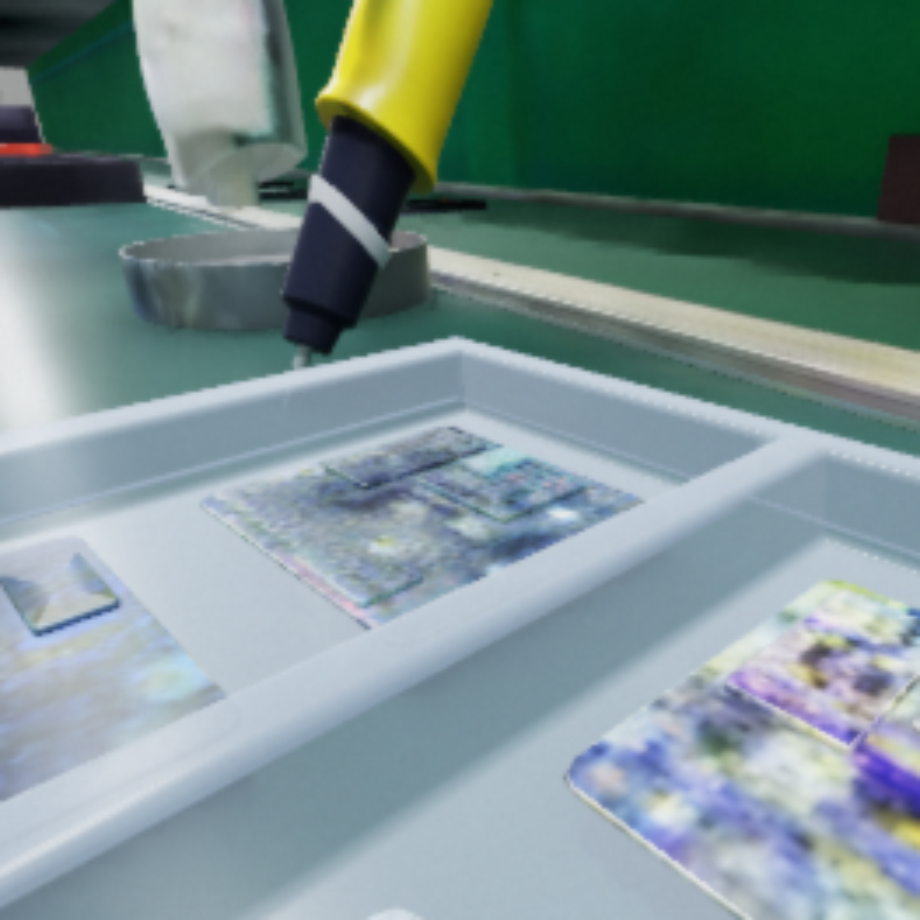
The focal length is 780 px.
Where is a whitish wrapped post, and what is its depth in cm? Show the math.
Pixel: (201, 92)
Edges: (147, 91), (296, 66)
Span in pixels = √((296 − 147)² + (91 − 66)²) = 151 px
Physical span ≈ 13.4 cm
Distance = focal length × physical span ÷ span in pixels = 780 × 13.4 ÷ 151 = 69.2 cm
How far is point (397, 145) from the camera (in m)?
0.206
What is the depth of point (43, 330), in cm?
30.4
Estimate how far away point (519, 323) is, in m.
0.313
